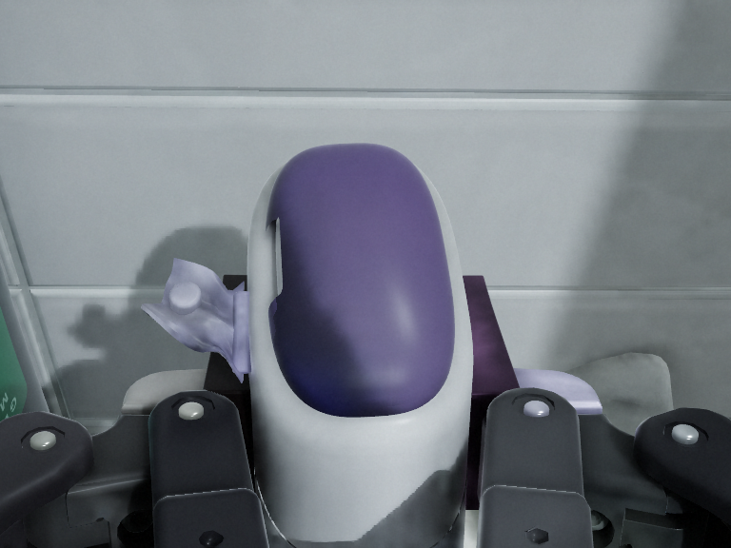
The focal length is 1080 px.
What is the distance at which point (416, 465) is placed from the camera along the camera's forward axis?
0.134 metres

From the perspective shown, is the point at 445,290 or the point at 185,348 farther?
the point at 185,348

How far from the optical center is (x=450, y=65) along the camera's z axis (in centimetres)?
23.7

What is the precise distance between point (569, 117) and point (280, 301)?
13.6cm

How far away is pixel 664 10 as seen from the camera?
0.228m

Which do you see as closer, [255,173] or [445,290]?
[445,290]

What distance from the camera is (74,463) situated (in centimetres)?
13.1

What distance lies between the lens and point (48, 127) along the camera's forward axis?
24.6cm

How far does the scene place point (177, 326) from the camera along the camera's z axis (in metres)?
0.140

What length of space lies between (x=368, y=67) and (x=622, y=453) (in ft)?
0.398

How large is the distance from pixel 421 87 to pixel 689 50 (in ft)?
0.192

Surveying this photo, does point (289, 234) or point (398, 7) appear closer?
point (289, 234)

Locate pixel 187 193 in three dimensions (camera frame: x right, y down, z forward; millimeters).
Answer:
(-44, -20, 266)

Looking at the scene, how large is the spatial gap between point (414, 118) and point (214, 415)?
12.7 centimetres

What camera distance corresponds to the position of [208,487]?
0.125 meters

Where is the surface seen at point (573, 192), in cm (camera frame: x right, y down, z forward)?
(5.2, -2.0, 27.3)

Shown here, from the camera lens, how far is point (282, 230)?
0.141 meters
